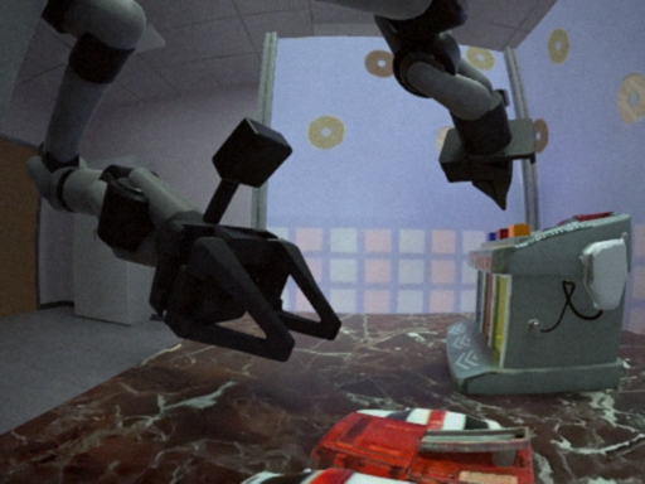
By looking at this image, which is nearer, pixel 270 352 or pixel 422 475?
pixel 422 475

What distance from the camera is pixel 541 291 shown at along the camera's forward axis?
239mm

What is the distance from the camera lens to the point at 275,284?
24.1 centimetres

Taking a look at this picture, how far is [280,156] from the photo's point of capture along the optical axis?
22.1 centimetres

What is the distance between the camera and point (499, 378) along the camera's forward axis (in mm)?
242

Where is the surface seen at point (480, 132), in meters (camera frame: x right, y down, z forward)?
(0.147, -0.101, 0.265)

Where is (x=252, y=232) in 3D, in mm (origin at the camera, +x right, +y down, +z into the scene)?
(-53, -7, 243)

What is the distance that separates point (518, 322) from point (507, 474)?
18.8cm

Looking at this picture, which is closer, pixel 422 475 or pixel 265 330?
pixel 422 475

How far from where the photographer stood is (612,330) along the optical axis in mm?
210

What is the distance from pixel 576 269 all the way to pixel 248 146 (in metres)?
0.286

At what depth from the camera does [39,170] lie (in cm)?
35.4

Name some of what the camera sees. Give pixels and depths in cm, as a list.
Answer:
- white hexagonal toy attachment (607, 286): 18.7 cm

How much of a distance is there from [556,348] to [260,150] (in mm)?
300

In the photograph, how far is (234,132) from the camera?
0.201 meters

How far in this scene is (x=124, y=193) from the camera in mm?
226

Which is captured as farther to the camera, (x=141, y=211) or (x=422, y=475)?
(x=141, y=211)

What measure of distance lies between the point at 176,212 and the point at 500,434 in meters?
0.255
